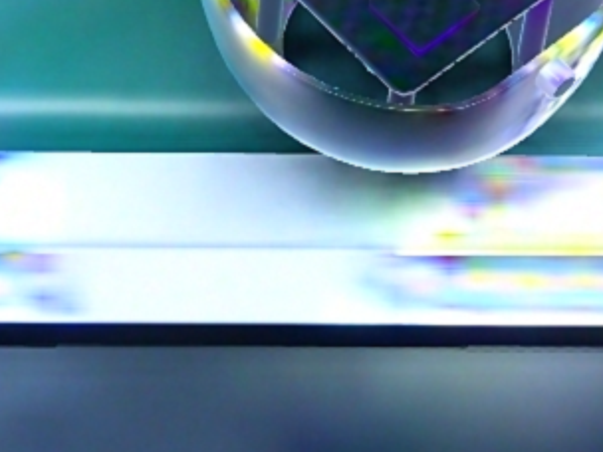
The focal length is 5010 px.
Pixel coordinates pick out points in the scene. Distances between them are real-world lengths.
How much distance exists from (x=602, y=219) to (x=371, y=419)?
53 millimetres

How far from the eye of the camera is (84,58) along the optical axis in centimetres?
86.2

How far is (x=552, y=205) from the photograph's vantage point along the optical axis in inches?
33.54

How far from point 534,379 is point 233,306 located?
5.3cm

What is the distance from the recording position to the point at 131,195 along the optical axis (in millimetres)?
847

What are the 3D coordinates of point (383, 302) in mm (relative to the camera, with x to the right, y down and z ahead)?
(14, 13, 841)

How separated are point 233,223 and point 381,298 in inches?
1.12

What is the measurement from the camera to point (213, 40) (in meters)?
0.865

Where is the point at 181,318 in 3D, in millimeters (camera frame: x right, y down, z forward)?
(-20, 15, 837)

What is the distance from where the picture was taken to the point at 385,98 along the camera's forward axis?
2.828 ft

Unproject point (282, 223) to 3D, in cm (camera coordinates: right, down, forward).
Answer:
(-0.3, -0.1, 84.7)

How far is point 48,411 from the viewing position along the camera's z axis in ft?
2.742

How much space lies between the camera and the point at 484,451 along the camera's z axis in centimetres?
83.8

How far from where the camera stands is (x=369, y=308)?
2.756 ft

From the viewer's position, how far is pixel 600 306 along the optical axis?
843mm
